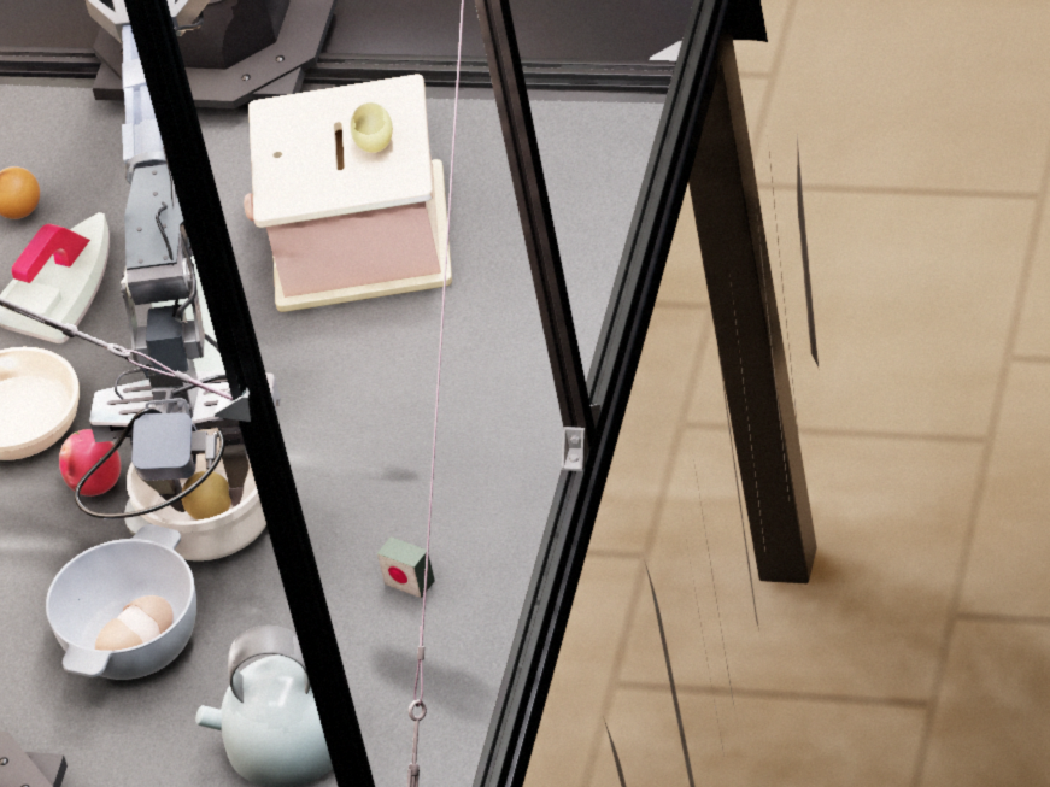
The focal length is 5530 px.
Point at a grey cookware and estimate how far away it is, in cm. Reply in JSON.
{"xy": [145, 561], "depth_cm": 444.8}
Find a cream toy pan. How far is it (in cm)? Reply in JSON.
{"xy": [10, 386], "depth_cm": 465.6}
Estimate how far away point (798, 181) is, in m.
5.09
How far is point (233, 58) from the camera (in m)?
4.83
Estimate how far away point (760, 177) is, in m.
5.77
